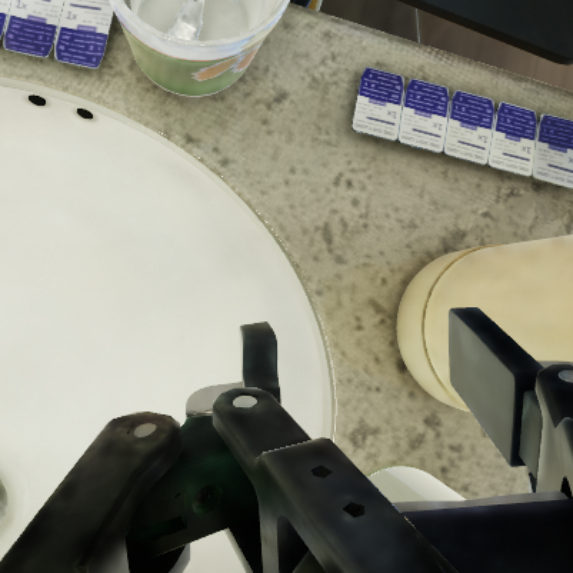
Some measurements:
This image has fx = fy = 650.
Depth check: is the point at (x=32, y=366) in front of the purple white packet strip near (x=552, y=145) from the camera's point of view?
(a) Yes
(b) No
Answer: (b) No
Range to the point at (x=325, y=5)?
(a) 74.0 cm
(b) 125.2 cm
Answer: (b) 125.2 cm
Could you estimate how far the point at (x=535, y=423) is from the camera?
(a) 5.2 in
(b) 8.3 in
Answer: (a) 5.2 in
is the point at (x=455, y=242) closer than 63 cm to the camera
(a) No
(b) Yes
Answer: (b) Yes
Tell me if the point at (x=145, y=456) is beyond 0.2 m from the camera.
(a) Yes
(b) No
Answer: (b) No
